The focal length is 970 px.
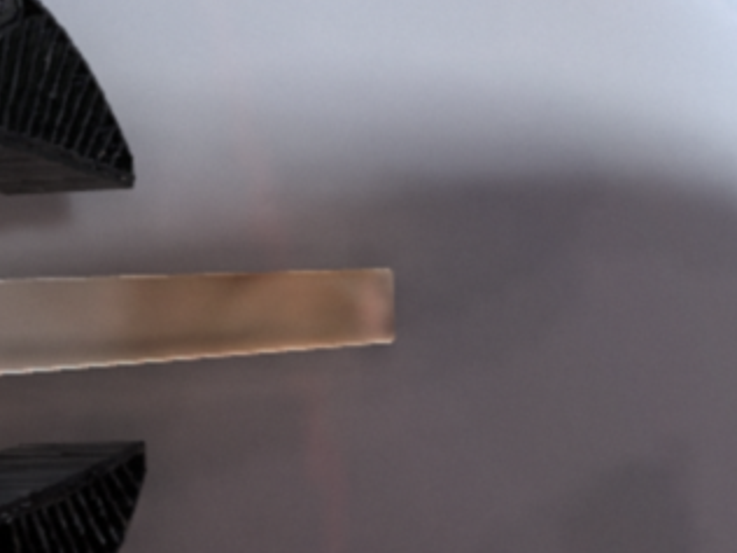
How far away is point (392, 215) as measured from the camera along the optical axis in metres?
0.256

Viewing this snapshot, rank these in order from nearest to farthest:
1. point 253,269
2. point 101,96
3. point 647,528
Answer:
1. point 101,96
2. point 253,269
3. point 647,528

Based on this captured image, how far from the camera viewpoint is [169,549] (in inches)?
8.65

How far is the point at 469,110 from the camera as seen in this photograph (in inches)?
10.69

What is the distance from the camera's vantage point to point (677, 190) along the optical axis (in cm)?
31.8

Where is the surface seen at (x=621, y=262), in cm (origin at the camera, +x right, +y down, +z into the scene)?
(8.0, -0.4, 30.2)

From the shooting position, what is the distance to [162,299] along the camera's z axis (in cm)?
20.3

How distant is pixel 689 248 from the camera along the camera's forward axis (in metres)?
0.320

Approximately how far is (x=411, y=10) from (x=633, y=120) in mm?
89

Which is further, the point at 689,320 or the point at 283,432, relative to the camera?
the point at 689,320

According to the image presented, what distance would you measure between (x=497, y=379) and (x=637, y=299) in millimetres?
63

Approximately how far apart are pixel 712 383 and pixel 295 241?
16.6cm

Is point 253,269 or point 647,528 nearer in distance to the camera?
point 253,269

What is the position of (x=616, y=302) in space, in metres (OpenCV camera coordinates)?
(0.078, 0.008, 0.300)

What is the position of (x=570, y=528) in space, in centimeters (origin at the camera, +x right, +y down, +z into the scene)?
(6.1, 7.6, 28.5)

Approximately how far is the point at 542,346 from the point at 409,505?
6.3 cm

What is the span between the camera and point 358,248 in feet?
0.819

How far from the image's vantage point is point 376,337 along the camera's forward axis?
0.231 metres

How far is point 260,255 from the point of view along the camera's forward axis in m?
0.235

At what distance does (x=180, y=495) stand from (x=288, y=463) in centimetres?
2.7

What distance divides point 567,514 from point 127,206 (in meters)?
0.157

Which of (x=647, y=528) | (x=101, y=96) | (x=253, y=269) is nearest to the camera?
(x=101, y=96)
